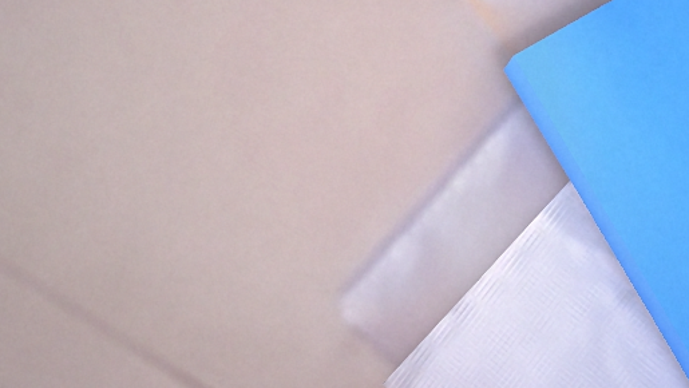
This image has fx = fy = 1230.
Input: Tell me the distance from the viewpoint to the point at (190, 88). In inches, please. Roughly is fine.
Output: about 25 in
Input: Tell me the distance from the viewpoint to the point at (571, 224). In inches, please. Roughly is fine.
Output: about 23 in
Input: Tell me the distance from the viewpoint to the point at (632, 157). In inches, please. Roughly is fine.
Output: about 22 in
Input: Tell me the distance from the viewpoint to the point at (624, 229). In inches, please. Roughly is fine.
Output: about 22 in
